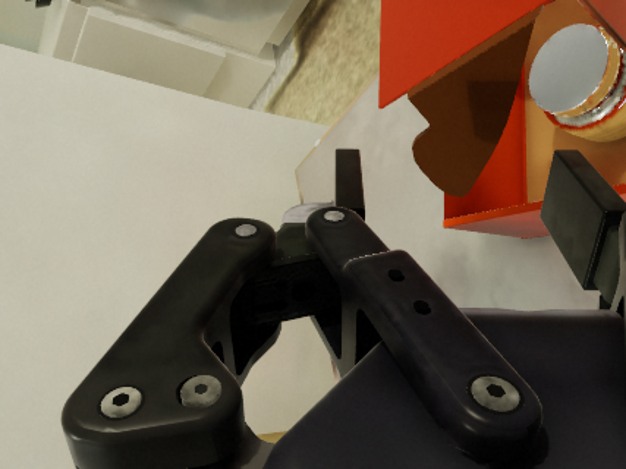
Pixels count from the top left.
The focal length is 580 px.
Q: depth of the silver lid near (593, 69)
A: Looks like 385 mm.
Q: How far does the surface at (417, 381) lie from the point of view of this shot?
A: Its depth is about 81 mm.
Q: From this vantage point, how far off is the surface at (503, 315)?
A: It's about 98 mm away.
Q: The surface at (617, 126) is how far from the camera?
A: Roughly 406 mm.
Q: Which one is more distant from the lens: the surface at (433, 355) or the surface at (537, 90)?
A: Looks like the surface at (537, 90).
